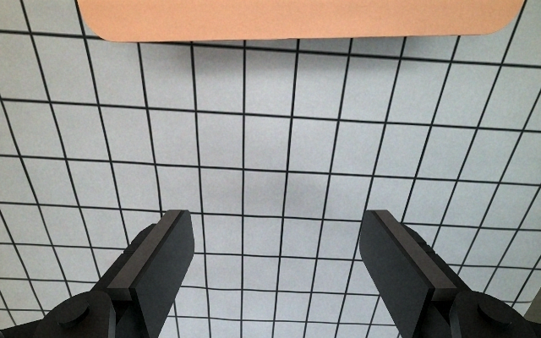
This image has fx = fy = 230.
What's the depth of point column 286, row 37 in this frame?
113 mm
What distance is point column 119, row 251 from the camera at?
238 mm
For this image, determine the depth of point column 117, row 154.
200 mm
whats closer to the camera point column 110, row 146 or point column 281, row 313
point column 110, row 146
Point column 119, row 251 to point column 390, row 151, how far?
277 mm
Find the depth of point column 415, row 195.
214 mm
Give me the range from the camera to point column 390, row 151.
199 mm
